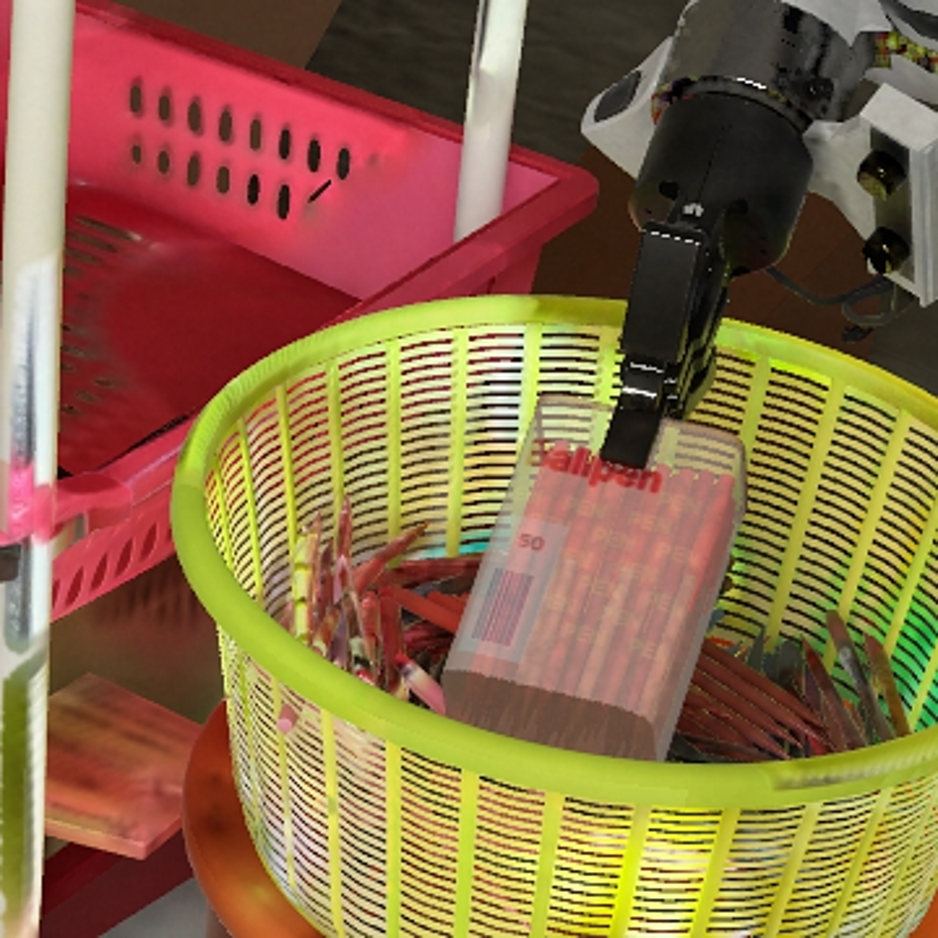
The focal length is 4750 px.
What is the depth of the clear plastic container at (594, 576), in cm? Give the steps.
Actual size ≈ 10.6 cm
Edge pixels: (487, 542), (710, 614)
Apparent size = √((710 - 487)² + (614 - 542)²) = 234 px
Depth = focal length × actual size / apparent size = 4750 × 10.6 / 234 = 215.2 cm
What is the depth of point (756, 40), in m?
2.144
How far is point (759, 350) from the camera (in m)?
2.303
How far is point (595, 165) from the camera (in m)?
3.110
